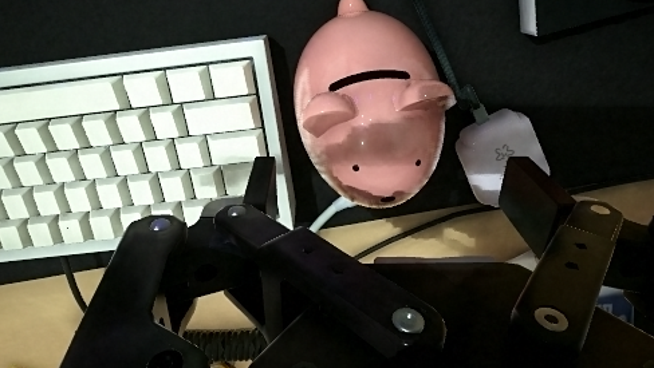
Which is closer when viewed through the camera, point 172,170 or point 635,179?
point 172,170

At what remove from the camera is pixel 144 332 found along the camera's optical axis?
76 mm

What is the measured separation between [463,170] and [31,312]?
358 millimetres

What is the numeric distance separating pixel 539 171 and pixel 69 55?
0.258m

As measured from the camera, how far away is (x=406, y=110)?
171 mm

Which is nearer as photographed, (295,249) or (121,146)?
(295,249)

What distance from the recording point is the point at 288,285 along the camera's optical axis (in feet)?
0.312

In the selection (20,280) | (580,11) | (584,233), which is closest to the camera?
(584,233)

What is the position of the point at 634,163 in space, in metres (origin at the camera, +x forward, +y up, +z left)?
(0.289, 0.014, -0.211)

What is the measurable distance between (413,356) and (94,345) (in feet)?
0.179

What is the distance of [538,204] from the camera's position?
13.7 centimetres

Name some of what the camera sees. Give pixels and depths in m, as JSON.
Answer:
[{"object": "braided cable", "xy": [468, 95], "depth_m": 0.251}, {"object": "white cable", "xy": [326, 216], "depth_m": 0.295}]

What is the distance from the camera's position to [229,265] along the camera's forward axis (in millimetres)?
114

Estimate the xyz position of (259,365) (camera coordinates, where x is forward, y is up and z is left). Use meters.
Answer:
(0.073, -0.031, 0.012)

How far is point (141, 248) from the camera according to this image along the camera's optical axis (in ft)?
0.321

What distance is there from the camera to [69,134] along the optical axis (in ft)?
0.777

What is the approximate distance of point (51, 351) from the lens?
0.368 meters

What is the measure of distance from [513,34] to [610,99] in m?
0.080
